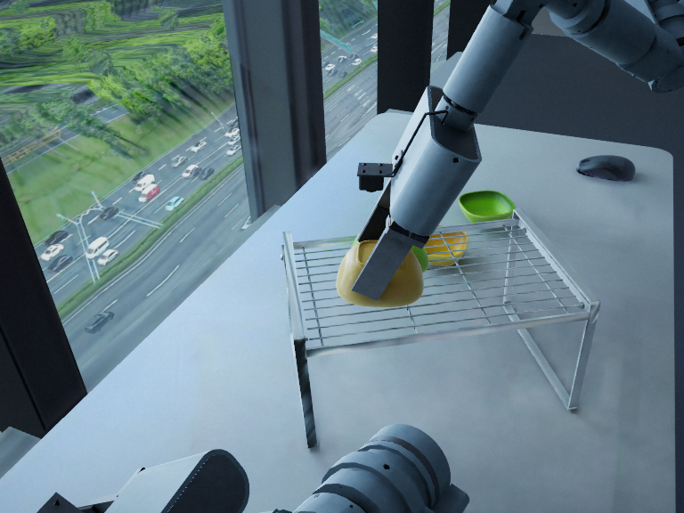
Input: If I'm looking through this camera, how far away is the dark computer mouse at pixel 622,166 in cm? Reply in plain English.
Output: Depth: 125.0 centimetres.
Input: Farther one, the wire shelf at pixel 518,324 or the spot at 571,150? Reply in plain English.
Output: The spot at 571,150 lies farther out.
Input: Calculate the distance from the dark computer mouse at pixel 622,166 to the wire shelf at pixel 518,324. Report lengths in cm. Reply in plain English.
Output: I get 73.8 centimetres.
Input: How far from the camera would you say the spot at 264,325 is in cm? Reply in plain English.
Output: It's about 91.4 centimetres away.
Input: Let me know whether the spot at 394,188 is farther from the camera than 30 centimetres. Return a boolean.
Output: true
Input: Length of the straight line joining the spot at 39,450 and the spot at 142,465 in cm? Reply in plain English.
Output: Close to 13.1 centimetres.
